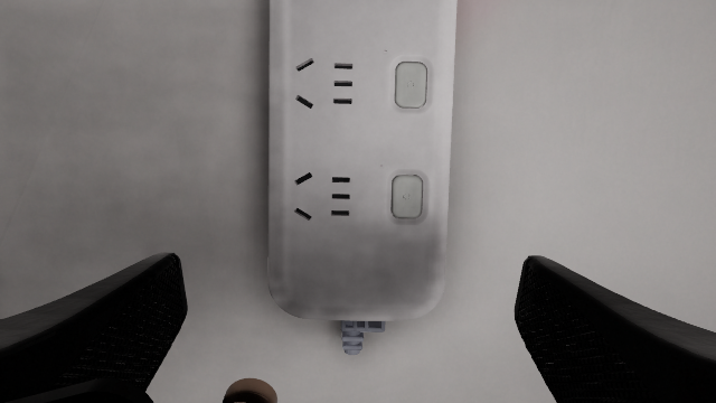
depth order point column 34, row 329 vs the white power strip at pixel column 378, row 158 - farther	The white power strip at pixel column 378, row 158
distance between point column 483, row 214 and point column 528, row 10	4 inches
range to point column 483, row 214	8 inches
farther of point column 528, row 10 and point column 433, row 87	Point column 528, row 10
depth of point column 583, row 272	8 inches
